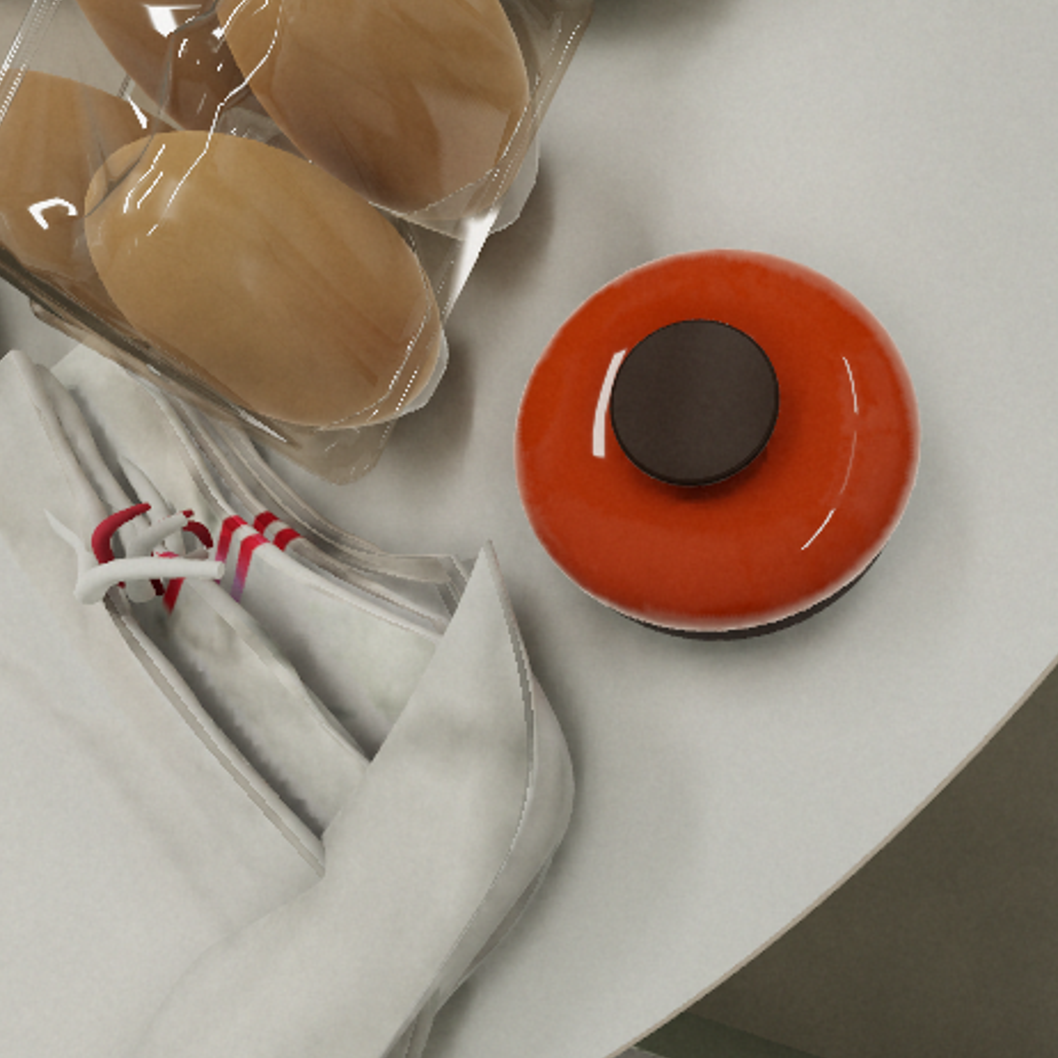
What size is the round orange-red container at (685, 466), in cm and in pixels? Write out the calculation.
True span ≈ 5.9 cm
Opposite edges: (616, 611), (819, 272)
Span in the image = √((819 - 616)² + (611 - 272)²) = 395 px
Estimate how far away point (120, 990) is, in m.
0.109
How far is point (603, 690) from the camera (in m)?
0.118
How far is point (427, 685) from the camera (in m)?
0.095
